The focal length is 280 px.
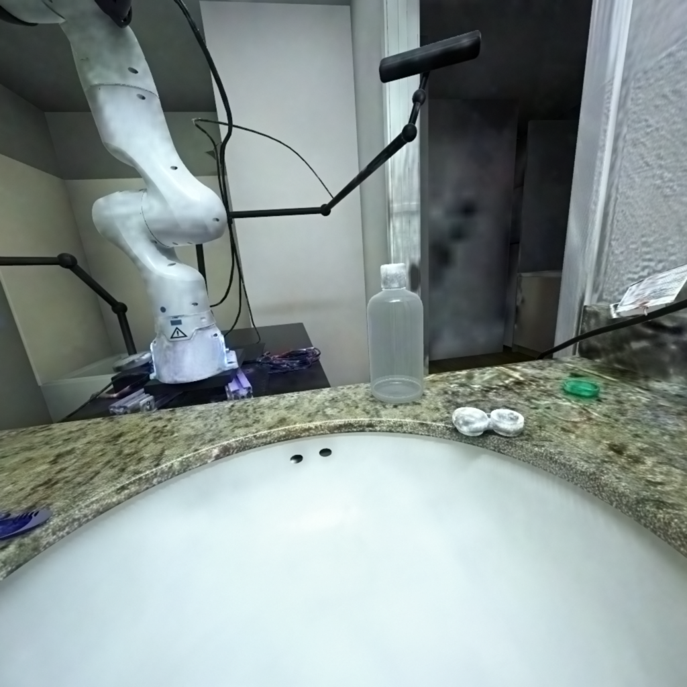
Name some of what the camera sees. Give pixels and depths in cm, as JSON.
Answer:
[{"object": "green bottle cap", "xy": [574, 386], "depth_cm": 34.2}, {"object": "clear bottle", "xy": [394, 346], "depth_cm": 31.8}, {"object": "black power cord", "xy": [630, 323], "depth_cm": 31.9}]

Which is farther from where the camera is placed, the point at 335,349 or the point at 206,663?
the point at 335,349

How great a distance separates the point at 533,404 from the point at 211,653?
14.61 inches

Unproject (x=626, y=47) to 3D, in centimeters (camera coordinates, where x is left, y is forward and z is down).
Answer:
(-36.7, 36.5, -38.3)

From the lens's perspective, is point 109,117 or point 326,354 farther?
point 326,354

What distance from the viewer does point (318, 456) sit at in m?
0.32

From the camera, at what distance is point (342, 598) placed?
0.26 metres

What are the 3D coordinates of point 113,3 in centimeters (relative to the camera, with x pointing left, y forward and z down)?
(31.8, 38.9, -46.9)

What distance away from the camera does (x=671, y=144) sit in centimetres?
33.3

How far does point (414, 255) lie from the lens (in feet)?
4.36

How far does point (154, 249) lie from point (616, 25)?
0.79m

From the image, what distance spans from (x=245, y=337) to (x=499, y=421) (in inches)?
50.32

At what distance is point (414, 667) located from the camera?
21.6 cm

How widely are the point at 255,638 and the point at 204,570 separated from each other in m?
0.07

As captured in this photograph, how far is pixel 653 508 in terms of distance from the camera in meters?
0.18

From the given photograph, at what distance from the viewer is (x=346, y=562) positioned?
0.28 metres

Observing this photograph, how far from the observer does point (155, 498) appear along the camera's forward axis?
0.844 feet

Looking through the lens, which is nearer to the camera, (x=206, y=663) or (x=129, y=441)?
(x=206, y=663)
